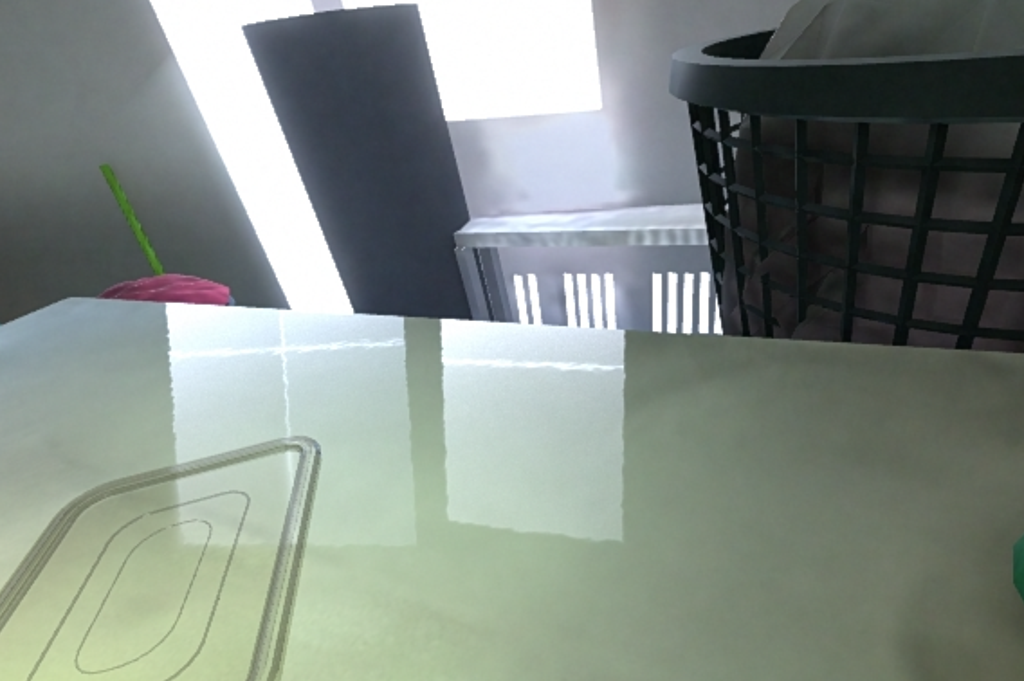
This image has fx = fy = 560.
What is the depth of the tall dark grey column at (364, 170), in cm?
103.6
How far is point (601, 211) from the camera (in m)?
1.130
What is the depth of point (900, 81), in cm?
22.6
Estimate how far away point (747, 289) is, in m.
0.380
